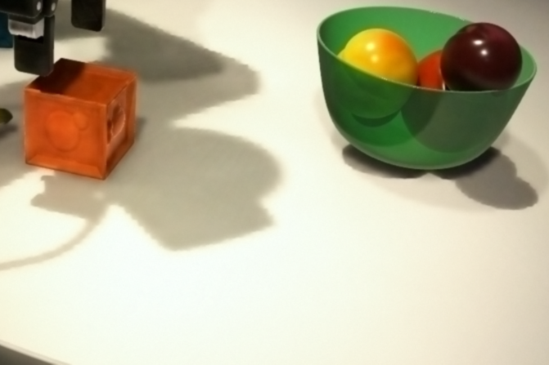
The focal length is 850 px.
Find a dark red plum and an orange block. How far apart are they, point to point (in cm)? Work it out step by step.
Dark red plum: pixel (461, 65), depth ≈ 53.0 cm
Orange block: pixel (87, 135), depth ≈ 52.8 cm
Difference in the image plane ≈ 23.6 cm
Depth difference = 53.0 - 52.8 = 0.2 cm
Total distance = √(difference in the image plane² + depth difference²) = √(23.6² + 0.2²) = 23.6 cm
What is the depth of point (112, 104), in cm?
53.5
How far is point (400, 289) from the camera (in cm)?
47.5
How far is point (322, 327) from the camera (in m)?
0.438
